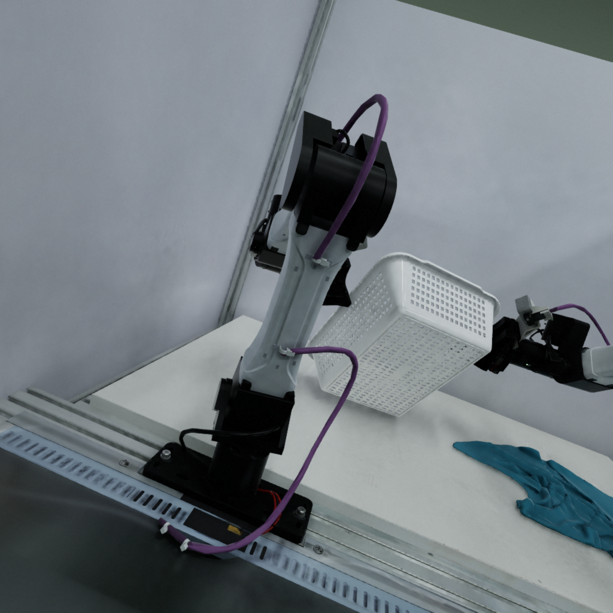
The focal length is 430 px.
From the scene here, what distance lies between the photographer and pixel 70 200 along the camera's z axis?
21.36 inches

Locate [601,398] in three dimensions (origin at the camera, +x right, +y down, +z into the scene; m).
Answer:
(0.797, 0.248, 1.172)

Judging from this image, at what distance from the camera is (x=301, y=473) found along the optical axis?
0.47 metres

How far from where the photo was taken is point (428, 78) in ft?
3.71

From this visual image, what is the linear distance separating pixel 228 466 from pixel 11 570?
203 millimetres

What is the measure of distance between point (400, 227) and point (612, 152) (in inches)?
21.33

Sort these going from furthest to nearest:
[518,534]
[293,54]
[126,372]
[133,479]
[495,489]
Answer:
[293,54], [126,372], [495,489], [518,534], [133,479]

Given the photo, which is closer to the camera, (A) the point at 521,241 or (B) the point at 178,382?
(B) the point at 178,382

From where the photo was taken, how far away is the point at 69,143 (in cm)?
50.8

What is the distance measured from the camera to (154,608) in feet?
1.16

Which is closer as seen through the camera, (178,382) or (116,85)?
(116,85)

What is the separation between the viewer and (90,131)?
0.53 meters

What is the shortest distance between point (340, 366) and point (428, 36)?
2.943 ft

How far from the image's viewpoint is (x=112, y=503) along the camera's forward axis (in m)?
0.44

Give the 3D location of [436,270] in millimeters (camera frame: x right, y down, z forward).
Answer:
(230, -64, 766)

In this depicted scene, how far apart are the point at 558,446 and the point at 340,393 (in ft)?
2.19

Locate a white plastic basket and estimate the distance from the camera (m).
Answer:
[401,281], 0.722 m

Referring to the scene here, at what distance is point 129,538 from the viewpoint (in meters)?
0.41
